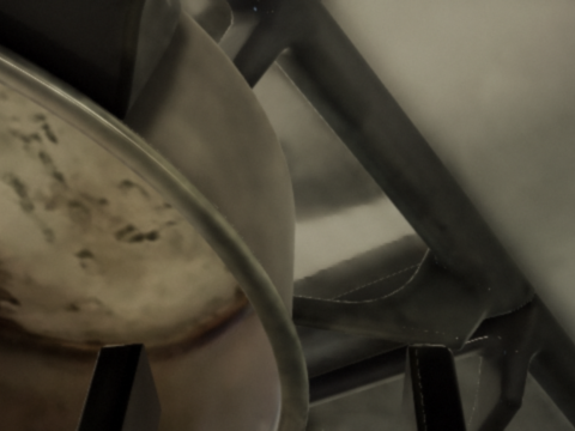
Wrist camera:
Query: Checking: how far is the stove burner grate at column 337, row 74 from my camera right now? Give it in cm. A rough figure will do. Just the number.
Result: 18
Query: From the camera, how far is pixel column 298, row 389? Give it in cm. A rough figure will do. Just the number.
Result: 14
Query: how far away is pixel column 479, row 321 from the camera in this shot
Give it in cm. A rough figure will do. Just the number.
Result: 21
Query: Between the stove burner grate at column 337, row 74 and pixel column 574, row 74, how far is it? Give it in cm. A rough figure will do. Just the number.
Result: 6
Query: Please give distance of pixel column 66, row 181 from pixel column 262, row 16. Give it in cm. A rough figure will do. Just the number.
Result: 6
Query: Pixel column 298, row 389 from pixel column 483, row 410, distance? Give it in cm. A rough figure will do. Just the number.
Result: 12
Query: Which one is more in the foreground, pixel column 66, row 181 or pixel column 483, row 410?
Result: pixel column 66, row 181
